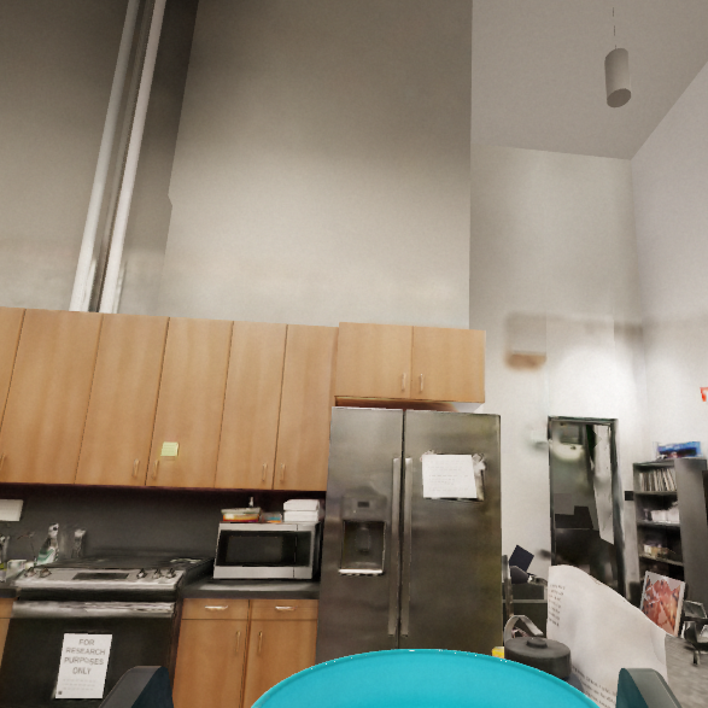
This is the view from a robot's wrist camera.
fingertip approach distance the surface at (503, 662) (inches): 0.6
the surface at (503, 662) side relative to gripper (left/right): right
wrist-cam vertical offset from the gripper axis to the surface at (503, 662) (inches): down 0.7
